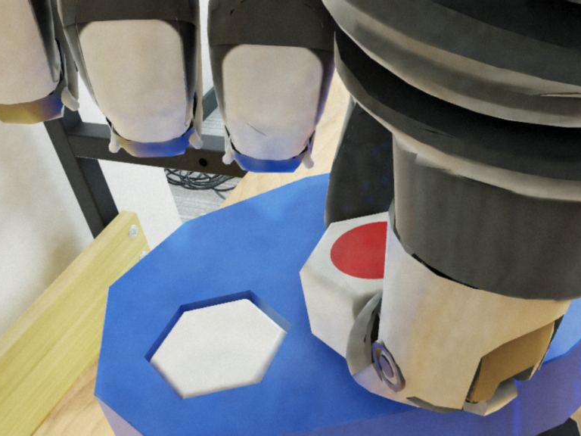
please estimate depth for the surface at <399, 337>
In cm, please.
7.4 cm
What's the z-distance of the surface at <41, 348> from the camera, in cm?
56.7 cm
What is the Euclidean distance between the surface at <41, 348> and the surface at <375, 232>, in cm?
50.8 cm
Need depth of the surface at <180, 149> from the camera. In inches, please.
4.0 in
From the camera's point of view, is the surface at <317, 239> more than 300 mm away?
no
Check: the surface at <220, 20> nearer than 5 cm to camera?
no
